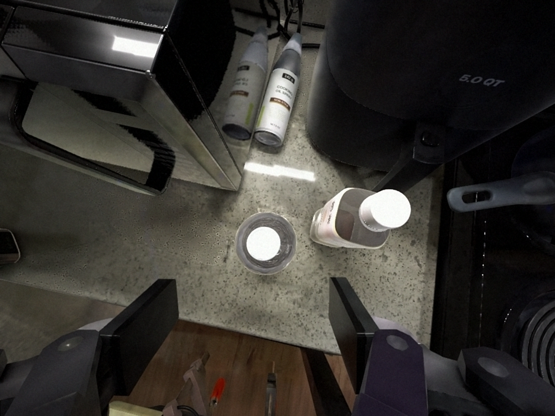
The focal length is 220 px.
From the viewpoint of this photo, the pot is 9.5 inches away.
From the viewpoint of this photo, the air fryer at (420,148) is 9.3 inches away.
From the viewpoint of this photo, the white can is 14.5 inches away.
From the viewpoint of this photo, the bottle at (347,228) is 8.2 inches away.
